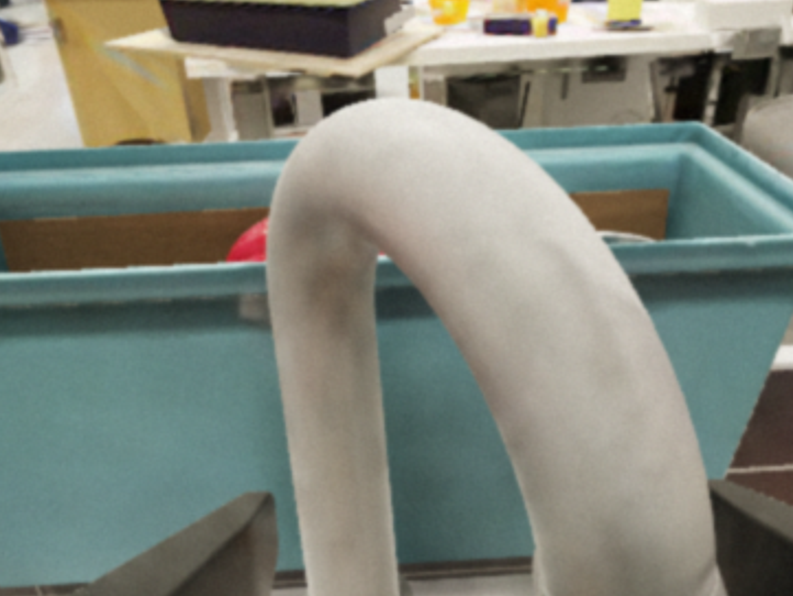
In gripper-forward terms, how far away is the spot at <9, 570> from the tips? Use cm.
About 10.2 cm, forward only.
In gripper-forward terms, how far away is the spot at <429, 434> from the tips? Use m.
Approximately 0.090 m.
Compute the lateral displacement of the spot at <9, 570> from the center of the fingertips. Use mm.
Probably 141 mm to the left.
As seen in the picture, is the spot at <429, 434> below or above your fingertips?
In the picture, the spot at <429, 434> is above the fingertips.
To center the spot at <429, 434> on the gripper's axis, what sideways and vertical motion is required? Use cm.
The gripper should go 0.7 cm to the left and 2.5 cm down.
